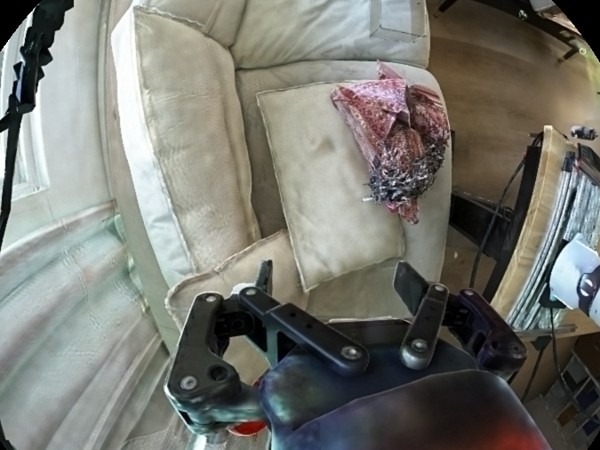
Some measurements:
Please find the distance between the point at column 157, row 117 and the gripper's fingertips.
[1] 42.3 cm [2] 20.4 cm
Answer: [1]
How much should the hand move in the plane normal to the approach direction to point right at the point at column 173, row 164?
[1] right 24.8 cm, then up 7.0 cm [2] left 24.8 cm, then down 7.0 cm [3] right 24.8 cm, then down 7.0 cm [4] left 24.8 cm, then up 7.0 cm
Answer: [4]
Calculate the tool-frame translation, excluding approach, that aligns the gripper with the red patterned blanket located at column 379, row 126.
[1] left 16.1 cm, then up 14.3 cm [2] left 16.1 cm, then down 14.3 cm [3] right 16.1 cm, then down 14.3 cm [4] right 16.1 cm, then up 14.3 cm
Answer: [4]
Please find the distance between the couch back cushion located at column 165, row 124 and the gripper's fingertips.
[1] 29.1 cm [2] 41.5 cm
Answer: [2]
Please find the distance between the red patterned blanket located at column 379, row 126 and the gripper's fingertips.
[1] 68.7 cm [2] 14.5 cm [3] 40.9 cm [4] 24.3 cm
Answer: [3]
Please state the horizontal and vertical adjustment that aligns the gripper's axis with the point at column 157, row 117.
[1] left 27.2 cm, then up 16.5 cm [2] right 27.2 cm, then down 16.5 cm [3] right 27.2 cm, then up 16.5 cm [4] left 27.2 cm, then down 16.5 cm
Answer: [1]
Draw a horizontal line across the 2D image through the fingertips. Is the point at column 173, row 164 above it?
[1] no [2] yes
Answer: [2]
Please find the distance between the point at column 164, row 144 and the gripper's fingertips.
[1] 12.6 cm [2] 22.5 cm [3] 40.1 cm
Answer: [3]
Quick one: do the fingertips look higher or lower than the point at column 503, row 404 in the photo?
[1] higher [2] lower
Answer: [1]
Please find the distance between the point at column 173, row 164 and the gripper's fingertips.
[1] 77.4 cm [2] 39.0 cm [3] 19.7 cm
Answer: [2]
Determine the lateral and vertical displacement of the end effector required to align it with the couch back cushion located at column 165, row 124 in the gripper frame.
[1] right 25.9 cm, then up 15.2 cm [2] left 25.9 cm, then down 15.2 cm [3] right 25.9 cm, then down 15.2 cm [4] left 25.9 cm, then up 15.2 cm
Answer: [4]
